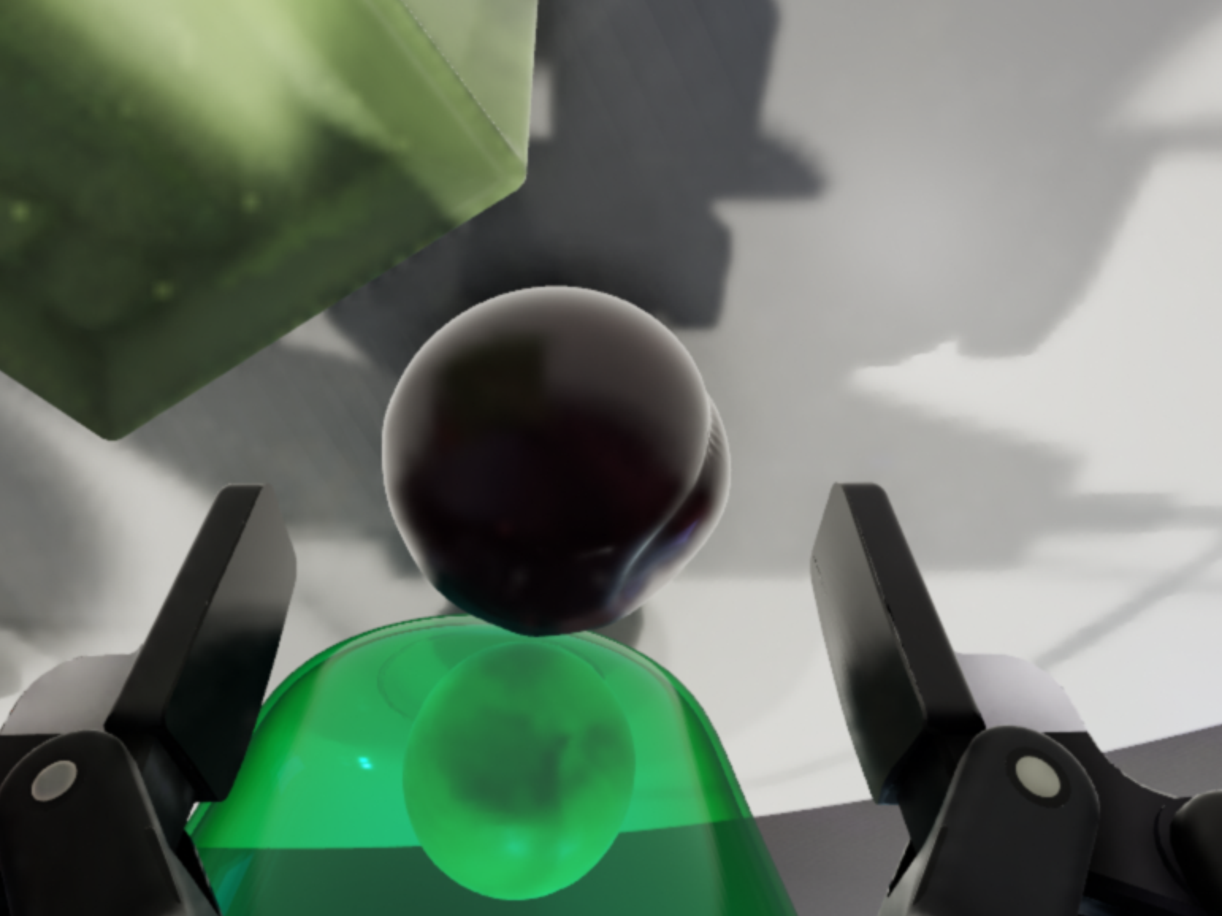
I'm about to grab the dark red toy plum. How wide is it?
=> The real-world width of the dark red toy plum is close to 47mm.
what is distance of the dark red toy plum to the camera
=> The dark red toy plum has a depth from the camera of 94mm.
